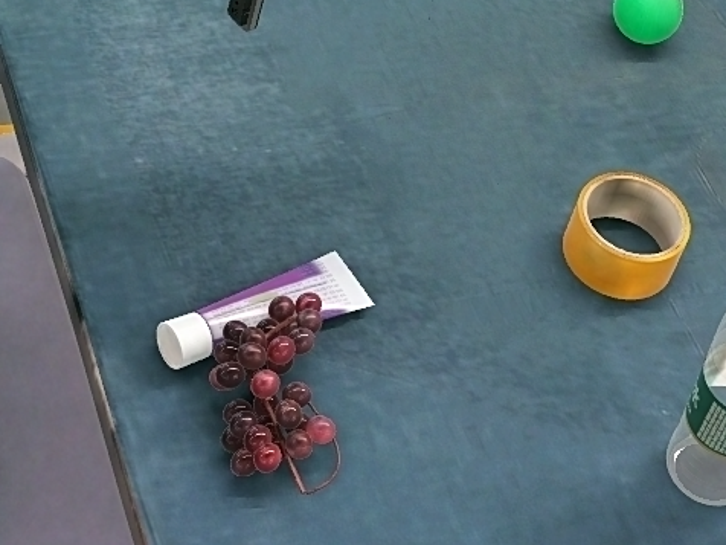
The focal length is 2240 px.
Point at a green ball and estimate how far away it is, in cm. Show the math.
Pixel: (638, 19)
Edges: (613, 9), (682, 9)
Size in the image = 682 - 613 = 69 px
Physical size: about 5.9 cm
Distance from the camera = focal length * physical size / size in the image = 2240 * 5.9 / 69 = 191.5 cm
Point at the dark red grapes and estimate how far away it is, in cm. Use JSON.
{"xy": [293, 333], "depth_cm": 155.9}
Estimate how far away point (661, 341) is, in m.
1.685
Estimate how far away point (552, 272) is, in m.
1.708
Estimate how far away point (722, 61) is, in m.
1.921
